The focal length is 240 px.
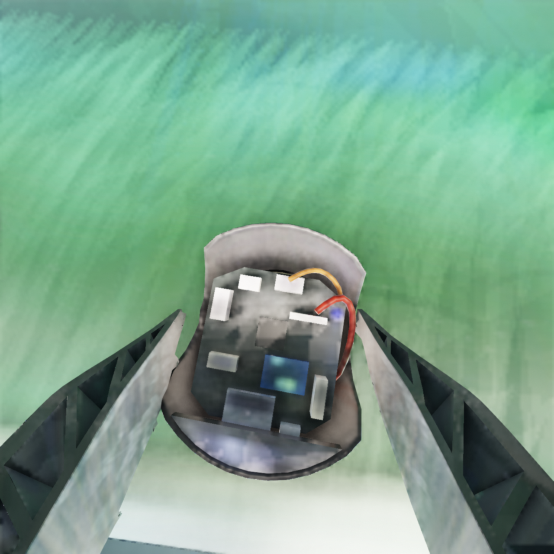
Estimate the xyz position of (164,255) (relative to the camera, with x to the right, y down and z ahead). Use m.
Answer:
(-0.063, -0.012, 0.135)

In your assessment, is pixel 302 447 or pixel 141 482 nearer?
pixel 302 447

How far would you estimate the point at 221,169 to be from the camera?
0.149m

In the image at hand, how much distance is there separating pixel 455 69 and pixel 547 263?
14.5cm

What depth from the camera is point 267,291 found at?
0.280 feet

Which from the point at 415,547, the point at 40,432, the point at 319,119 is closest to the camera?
the point at 40,432

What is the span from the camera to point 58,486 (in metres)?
0.045

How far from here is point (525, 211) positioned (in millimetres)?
142

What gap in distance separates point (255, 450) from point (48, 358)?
0.118 metres

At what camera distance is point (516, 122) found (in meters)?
0.158

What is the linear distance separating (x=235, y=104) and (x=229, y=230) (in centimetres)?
12.7

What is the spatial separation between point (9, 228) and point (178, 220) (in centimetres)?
9.7

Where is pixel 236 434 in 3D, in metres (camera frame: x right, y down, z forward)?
(-0.013, 0.050, 0.076)

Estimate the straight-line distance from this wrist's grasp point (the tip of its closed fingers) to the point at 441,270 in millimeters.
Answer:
102

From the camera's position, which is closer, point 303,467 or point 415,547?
point 303,467

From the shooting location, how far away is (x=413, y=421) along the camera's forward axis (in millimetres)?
58

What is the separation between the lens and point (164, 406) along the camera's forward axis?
7.8 centimetres

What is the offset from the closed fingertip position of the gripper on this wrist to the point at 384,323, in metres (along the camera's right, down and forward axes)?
(0.059, 0.005, 0.026)

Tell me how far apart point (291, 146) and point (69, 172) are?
0.457ft

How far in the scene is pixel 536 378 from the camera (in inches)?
4.69

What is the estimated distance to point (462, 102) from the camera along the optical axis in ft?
0.533

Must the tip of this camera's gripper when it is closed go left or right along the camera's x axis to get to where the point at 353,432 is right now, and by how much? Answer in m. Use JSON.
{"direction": "right", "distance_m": 0.027}

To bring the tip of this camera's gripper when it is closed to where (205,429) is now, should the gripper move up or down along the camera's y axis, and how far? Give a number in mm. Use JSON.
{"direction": "down", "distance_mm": 30}

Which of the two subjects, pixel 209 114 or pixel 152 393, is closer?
pixel 152 393

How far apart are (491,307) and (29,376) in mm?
239

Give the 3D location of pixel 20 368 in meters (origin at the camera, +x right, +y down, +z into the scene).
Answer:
(-0.128, 0.046, 0.120)

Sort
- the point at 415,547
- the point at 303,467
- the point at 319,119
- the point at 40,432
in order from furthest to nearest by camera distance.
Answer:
the point at 319,119 > the point at 415,547 > the point at 303,467 > the point at 40,432
